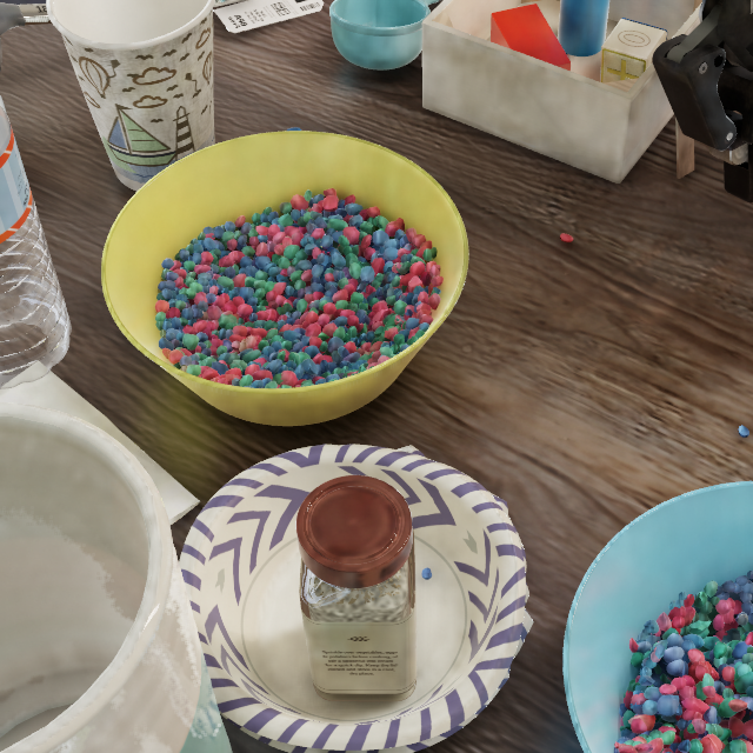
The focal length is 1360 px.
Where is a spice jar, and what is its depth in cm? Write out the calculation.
Pixel: (372, 667)
Edge pixels: (302, 618), (416, 615)
Apparent size = √((416 − 302)² + (618 − 615)²) = 114 px
True size ≈ 4.4 cm
Distance from the camera = focal length × true size ÷ apparent size = 1360 × 4.4 ÷ 114 = 52.5 cm
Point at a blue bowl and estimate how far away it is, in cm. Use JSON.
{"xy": [644, 567], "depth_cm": 55.7}
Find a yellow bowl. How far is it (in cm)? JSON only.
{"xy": [151, 217], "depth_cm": 68.7}
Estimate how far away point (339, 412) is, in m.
0.65
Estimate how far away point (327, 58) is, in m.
0.85
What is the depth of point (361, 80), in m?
0.84
